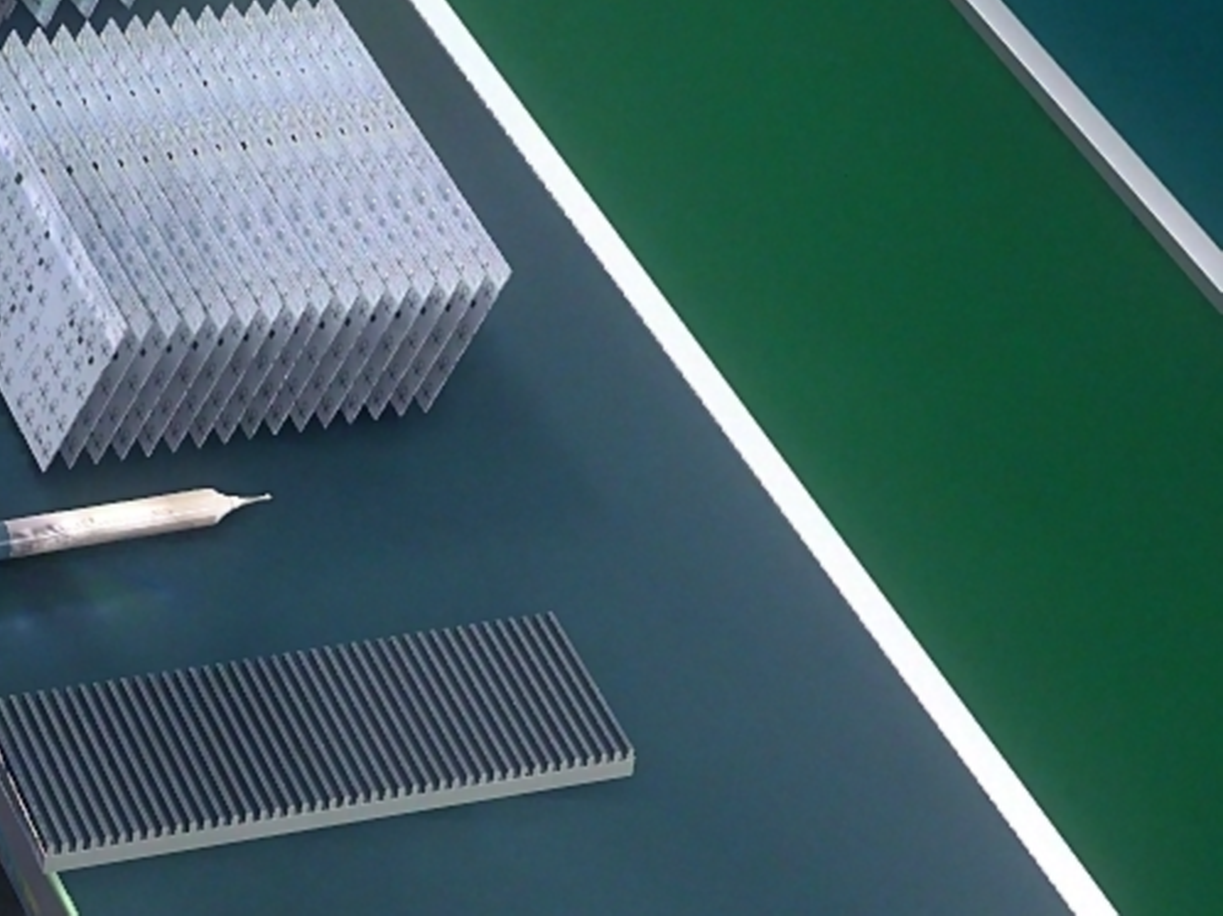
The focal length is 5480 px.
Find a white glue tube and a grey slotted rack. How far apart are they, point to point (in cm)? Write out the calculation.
White glue tube: pixel (79, 534), depth: about 373.8 cm
Grey slotted rack: pixel (151, 789), depth: about 353.3 cm
Offset in the image plane: about 16.1 cm
Depth offset = 373.8 - 353.3 = 20.5 cm
Distance = sqrt(offset in the image plane^2 + depth offset^2) = sqrt(16.1^2 + 20.5^2) = 26.1 cm
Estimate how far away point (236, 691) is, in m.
3.624
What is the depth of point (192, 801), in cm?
352.0
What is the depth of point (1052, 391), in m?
4.053
